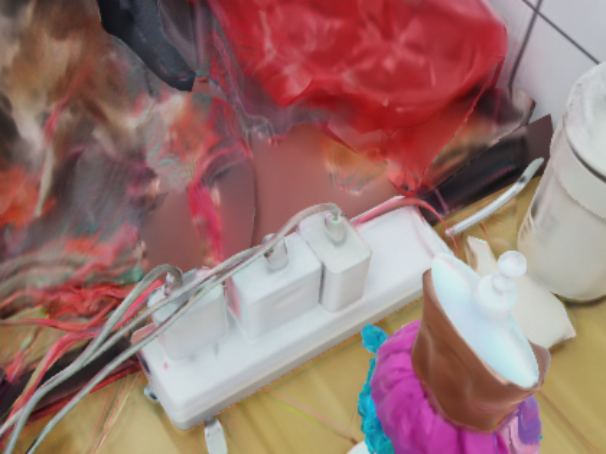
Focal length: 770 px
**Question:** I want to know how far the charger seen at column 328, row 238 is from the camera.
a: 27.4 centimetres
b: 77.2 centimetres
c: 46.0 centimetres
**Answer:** c

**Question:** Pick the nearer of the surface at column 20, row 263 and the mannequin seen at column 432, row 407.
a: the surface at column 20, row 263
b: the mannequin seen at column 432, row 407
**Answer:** b

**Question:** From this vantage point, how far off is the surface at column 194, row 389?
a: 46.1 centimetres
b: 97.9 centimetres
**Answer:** a

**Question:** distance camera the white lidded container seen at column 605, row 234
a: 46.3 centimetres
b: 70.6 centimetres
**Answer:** a

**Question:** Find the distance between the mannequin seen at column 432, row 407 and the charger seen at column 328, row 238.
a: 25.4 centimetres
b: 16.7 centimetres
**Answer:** b

